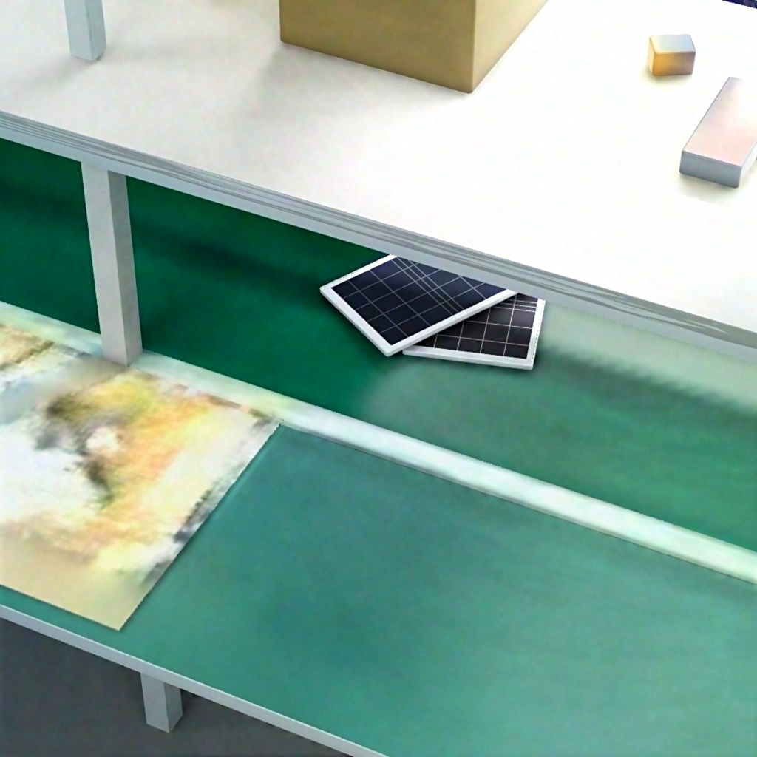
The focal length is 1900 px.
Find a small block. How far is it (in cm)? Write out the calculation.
Pixel: (662, 63)
Opposite edges: (671, 34), (671, 76)
Size in the image = 76 − 34 = 42 px
Physical size ≈ 4.5 cm
Distance = focal length × physical size / size in the image = 1900 × 4.5 / 42 = 203.6 cm
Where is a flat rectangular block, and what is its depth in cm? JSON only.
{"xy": [724, 146], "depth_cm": 186.5}
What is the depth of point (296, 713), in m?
1.920
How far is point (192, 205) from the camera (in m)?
2.550
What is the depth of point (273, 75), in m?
2.008
